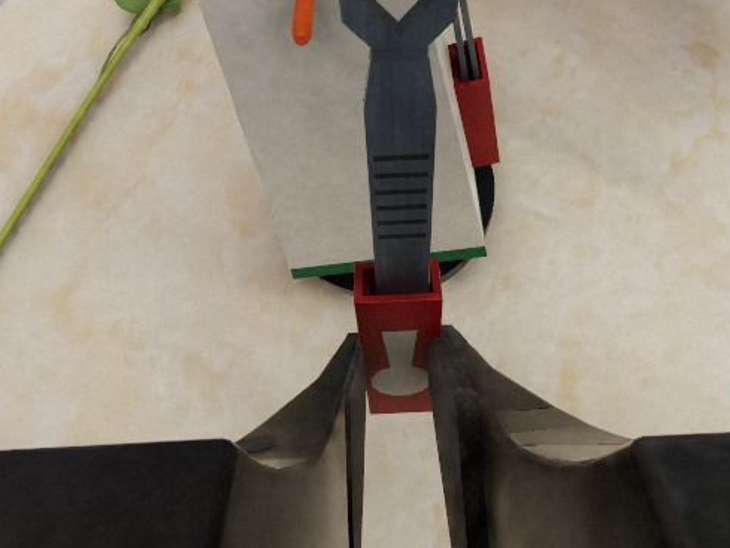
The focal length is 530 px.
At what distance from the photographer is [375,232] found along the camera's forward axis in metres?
0.11

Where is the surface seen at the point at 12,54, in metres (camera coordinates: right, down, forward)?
(-0.238, -0.149, 0.366)

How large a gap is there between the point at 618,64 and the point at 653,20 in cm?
3.7

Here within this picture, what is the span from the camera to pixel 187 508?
0.03 metres

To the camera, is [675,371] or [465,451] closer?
[465,451]

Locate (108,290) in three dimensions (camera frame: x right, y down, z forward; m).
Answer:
(-0.138, 0.009, 0.292)

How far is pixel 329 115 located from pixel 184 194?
0.563 feet

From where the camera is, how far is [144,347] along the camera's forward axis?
277mm

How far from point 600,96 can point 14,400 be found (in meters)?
0.35

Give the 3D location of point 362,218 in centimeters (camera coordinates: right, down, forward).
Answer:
(-0.1, -2.2, 20.9)

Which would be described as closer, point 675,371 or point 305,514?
point 305,514

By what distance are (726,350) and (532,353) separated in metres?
0.09

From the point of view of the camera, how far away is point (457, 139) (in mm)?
170

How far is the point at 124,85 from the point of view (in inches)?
13.38

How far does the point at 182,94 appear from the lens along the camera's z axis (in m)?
0.33

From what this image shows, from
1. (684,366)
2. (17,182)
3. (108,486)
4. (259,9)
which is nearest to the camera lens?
(108,486)

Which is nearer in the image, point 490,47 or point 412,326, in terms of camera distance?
point 412,326

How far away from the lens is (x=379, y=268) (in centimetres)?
11.7

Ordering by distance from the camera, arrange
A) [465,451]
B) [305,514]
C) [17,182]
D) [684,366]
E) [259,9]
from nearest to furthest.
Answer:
[305,514] → [465,451] → [259,9] → [684,366] → [17,182]

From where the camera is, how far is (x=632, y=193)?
0.26 meters

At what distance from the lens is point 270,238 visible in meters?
0.29

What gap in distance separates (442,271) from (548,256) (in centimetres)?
5.5

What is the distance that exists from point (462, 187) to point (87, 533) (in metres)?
0.17
